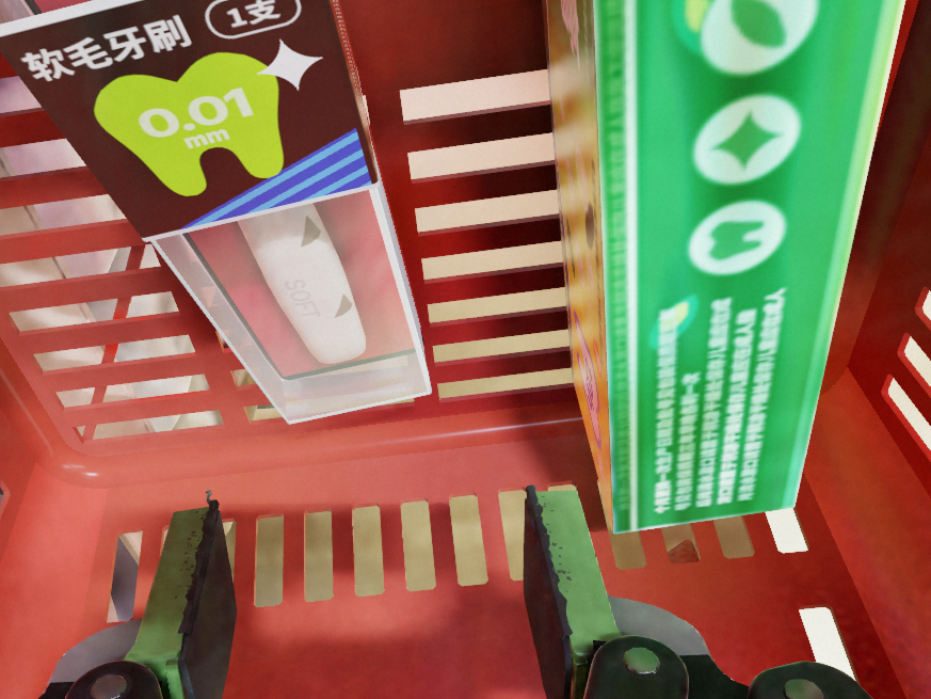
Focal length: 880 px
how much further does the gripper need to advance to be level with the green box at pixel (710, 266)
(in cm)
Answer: 1.6 cm ahead.
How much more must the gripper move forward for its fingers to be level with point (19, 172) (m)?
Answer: About 0.202 m, forward only.
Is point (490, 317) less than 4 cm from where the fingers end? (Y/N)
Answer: N
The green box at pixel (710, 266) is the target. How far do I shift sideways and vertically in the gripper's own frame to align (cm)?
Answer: Shift 5.8 cm right and 4.4 cm up.
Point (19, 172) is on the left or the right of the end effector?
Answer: From what I can see, left.
